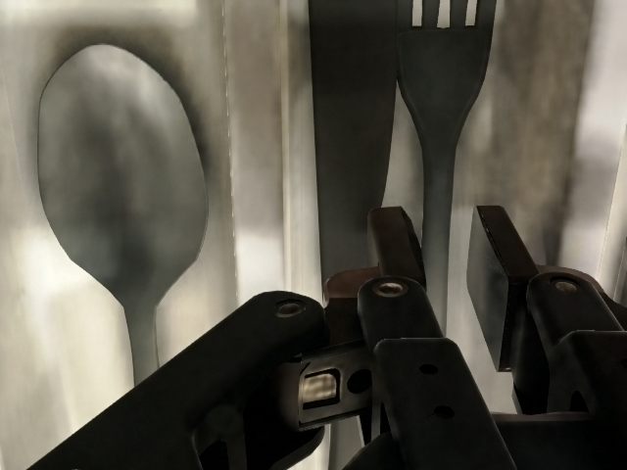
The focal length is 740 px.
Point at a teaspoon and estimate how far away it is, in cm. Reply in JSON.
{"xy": [94, 197], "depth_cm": 17.6}
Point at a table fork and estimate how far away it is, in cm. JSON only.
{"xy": [432, 93], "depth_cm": 16.8}
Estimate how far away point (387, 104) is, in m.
0.168
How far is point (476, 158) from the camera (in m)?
0.177
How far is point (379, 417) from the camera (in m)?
0.106
